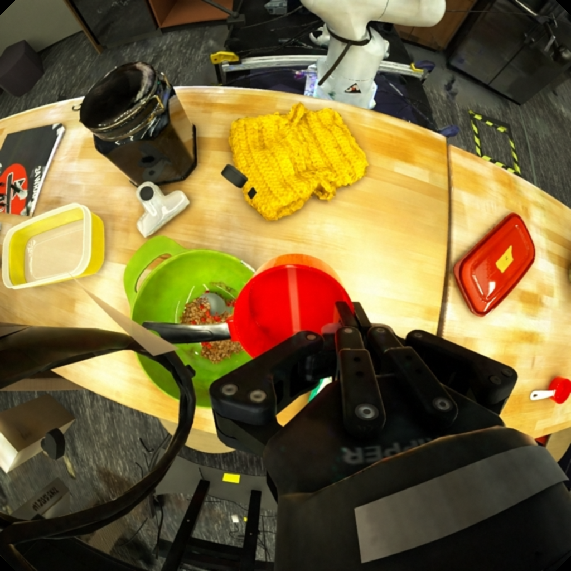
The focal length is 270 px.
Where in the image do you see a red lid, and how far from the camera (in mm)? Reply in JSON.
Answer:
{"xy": [484, 286], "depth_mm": 381}

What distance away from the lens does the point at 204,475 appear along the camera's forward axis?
1069 mm

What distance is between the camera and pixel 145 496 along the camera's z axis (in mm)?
75

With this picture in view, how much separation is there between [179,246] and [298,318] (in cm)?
18.3

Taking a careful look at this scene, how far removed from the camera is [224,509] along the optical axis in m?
1.275

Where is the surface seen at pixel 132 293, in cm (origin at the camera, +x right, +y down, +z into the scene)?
(-18.5, 0.9, 29.1)

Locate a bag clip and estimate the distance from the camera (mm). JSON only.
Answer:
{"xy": [169, 206], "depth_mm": 365}

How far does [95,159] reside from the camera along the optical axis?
1.269ft

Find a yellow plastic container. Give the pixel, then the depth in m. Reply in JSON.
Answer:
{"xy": [41, 256], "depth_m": 0.372}

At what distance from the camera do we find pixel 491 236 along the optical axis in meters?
0.392

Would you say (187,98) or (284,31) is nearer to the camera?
(187,98)

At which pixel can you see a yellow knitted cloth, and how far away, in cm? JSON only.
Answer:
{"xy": [285, 162], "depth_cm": 35.1}

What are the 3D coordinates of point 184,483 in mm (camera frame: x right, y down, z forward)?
(-517, 1018, 1065)

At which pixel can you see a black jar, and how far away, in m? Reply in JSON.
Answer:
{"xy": [129, 105], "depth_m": 0.216}

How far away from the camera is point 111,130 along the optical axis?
0.751 ft

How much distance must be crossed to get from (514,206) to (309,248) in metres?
0.456

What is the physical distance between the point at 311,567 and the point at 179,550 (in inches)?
44.60

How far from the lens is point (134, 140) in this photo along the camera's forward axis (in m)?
0.259

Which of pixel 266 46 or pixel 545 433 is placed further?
pixel 266 46

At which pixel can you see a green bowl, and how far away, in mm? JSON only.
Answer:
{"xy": [177, 277], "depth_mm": 343}

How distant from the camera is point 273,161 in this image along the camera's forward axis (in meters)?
0.350

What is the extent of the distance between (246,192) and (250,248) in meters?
0.083

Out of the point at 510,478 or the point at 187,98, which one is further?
the point at 187,98
